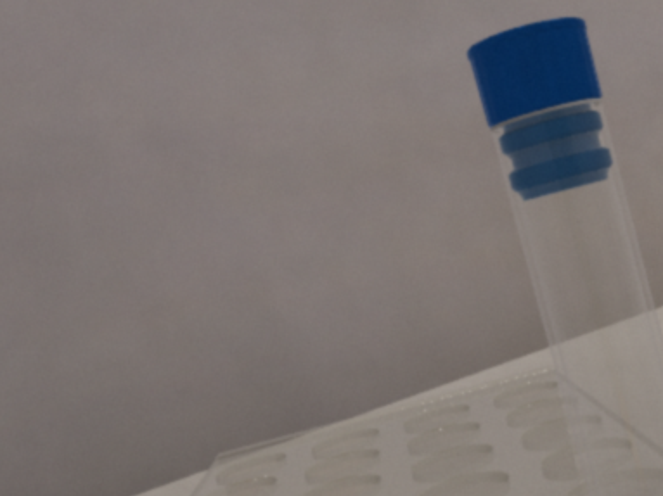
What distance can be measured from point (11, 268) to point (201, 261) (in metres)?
0.074

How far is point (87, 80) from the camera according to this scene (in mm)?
432

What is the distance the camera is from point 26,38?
1.392 ft

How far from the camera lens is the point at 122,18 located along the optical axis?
44.0 cm

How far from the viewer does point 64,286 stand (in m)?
0.421

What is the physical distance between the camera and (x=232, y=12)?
0.460m

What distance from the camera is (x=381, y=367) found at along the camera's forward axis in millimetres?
473

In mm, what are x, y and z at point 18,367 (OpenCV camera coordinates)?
(-118, 46, 412)

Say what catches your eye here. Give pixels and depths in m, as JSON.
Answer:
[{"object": "blue capped test tube", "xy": [636, 415], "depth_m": 0.093}]

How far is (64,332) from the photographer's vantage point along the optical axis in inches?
16.52

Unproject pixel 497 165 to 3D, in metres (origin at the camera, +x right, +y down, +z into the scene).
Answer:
(0.089, -0.044, 0.512)

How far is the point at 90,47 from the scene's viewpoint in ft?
1.424
